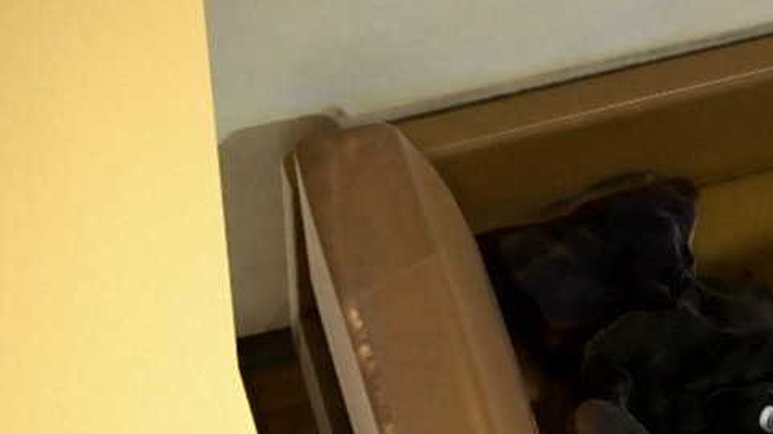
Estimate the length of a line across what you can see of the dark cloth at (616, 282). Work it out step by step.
Real size ≈ 26.6 cm
Edge pixels: (506, 316), (695, 258)
Size in pixels = √((695 - 506)² + (316 - 258)²) = 198 px
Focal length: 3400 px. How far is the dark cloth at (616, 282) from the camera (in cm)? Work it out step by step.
Depth = focal length × real size / size in pixels = 3400 × 26.6 / 198 = 456.8 cm
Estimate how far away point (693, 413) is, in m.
4.373
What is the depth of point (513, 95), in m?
4.490
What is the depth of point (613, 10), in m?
4.350
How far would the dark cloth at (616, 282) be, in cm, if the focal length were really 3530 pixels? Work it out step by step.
Depth = focal length × real size / size in pixels = 3530 × 26.6 / 198 = 474.2 cm
